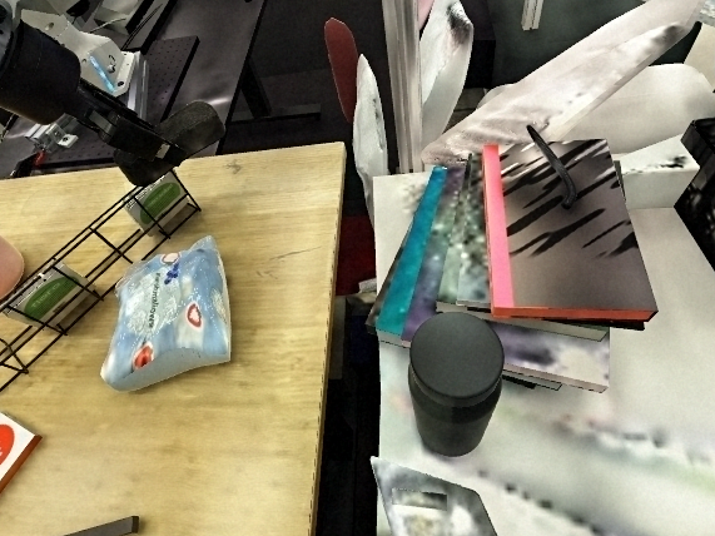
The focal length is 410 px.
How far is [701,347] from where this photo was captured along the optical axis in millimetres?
491

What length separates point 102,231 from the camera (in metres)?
0.705

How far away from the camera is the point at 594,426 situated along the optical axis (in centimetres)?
46.5

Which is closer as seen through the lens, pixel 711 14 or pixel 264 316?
pixel 264 316

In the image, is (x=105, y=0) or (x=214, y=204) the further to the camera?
(x=105, y=0)

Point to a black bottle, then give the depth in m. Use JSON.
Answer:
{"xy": [456, 393], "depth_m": 0.288}

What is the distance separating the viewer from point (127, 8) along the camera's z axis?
1237 millimetres

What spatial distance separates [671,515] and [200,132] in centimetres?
64.3

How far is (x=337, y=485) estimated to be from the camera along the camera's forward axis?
3.551ft

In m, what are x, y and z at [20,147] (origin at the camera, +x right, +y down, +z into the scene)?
(-0.814, -0.292, 0.983)

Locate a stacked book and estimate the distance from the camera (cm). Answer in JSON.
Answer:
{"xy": [530, 231], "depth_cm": 43.6}

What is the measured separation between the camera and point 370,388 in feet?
4.067

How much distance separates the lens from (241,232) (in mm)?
648

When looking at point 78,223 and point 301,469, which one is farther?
point 78,223

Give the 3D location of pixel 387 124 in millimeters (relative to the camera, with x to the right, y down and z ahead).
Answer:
(138, -661, 1895)

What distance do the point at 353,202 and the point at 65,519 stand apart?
4.485 feet

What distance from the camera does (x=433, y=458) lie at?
1.552 feet

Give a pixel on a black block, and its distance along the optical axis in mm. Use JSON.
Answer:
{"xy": [183, 129], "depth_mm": 466}

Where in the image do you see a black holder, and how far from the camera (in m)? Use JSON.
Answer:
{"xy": [53, 266], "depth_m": 0.521}

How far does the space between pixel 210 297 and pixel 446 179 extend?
0.355 m

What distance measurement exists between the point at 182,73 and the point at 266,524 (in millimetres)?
1023
